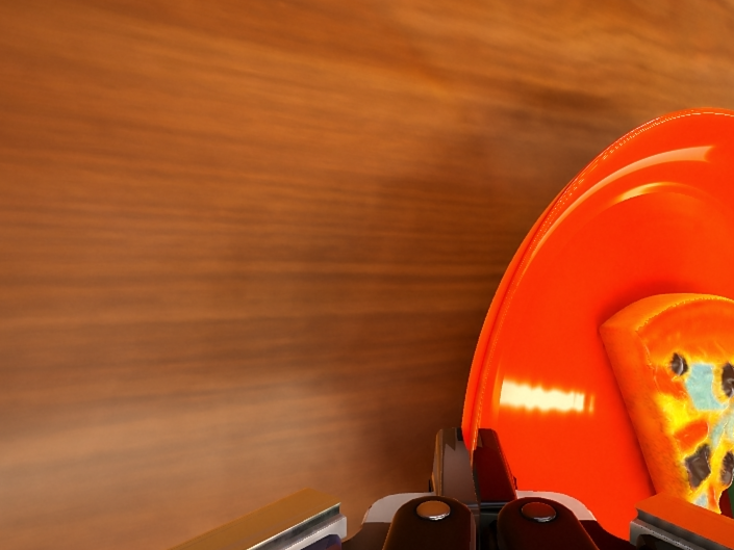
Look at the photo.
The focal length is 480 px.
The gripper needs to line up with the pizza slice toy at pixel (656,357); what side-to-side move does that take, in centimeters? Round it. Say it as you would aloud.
right by five centimetres

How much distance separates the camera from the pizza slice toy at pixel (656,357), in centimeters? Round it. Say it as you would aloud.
thirteen centimetres

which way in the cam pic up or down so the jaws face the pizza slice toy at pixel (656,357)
up

